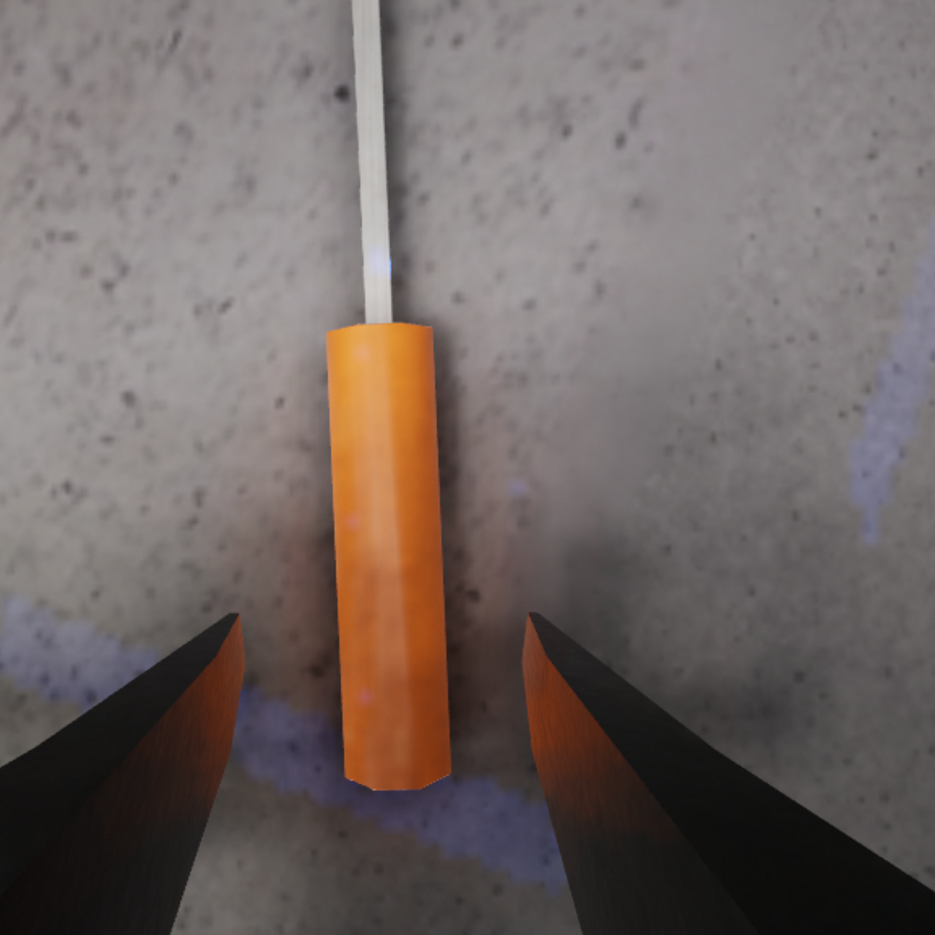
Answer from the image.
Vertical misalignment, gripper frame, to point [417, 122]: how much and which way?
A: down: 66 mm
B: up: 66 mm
B
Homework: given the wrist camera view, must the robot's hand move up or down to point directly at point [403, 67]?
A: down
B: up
B
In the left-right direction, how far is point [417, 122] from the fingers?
right: 7 mm
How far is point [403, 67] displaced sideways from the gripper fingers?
right: 4 mm
